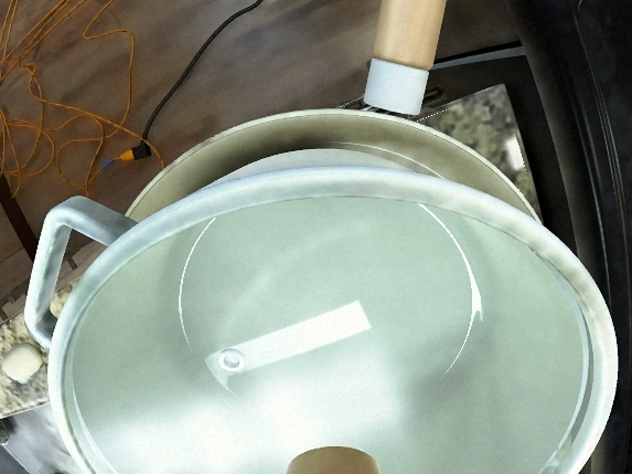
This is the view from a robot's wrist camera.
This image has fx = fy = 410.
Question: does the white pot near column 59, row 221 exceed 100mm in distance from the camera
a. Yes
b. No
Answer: a

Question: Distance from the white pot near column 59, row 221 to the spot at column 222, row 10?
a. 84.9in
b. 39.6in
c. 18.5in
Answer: b

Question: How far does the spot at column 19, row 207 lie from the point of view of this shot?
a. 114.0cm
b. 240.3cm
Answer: a

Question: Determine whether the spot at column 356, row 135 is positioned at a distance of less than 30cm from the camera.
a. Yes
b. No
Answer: a

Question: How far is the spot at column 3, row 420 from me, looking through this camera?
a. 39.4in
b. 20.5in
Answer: b

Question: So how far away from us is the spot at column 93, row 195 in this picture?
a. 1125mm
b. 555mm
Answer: a

